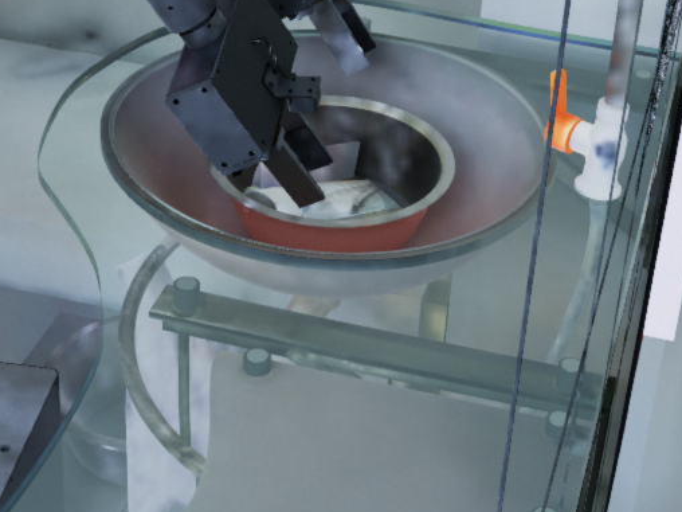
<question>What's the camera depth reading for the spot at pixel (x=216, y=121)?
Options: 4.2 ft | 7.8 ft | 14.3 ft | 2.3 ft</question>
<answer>4.2 ft</answer>
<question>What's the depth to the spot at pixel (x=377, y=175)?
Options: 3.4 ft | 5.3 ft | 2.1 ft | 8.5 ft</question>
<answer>5.3 ft</answer>
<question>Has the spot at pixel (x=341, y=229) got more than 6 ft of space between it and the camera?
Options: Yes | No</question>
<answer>No</answer>
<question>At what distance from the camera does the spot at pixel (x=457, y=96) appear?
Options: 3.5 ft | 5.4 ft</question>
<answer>5.4 ft</answer>
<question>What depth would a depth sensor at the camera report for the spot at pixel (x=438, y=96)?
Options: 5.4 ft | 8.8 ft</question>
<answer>5.4 ft</answer>
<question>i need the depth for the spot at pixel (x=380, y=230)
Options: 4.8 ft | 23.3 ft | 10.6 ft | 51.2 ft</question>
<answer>4.8 ft</answer>
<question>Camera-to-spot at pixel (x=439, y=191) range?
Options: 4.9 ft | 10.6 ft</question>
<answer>4.9 ft</answer>
